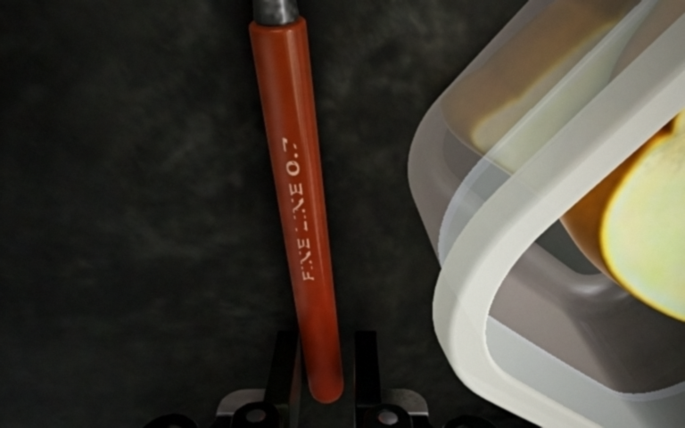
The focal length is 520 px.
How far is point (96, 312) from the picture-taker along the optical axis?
15.0 cm

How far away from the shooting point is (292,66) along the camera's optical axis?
109 mm

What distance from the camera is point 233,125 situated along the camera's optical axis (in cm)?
12.6

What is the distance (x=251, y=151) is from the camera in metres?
0.13

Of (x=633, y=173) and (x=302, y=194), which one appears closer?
(x=633, y=173)

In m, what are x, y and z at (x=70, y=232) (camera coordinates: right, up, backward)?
(-0.070, -0.005, -0.134)

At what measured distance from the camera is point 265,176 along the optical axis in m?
0.14

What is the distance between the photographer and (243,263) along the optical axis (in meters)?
0.15

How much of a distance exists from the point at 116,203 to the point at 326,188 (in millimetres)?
54

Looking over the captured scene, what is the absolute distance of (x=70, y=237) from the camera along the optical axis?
0.441 ft

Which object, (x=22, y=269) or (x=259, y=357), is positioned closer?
(x=22, y=269)

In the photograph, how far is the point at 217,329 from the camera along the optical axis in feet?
0.54

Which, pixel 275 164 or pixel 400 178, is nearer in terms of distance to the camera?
pixel 275 164

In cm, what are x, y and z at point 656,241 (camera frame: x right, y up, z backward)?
(7.0, -0.6, -11.6)

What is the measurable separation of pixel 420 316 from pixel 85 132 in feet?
0.39

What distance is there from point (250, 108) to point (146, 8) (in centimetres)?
3.0

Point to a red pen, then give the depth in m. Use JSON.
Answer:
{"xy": [314, 305], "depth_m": 0.149}
